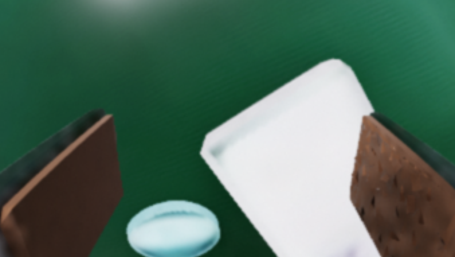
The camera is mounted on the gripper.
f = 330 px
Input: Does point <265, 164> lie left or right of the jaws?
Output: right
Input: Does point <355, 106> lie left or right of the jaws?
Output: right
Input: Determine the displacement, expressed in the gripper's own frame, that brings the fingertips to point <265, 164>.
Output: right: 0.5 inches, down: 1.0 inches and forward: 1.9 inches
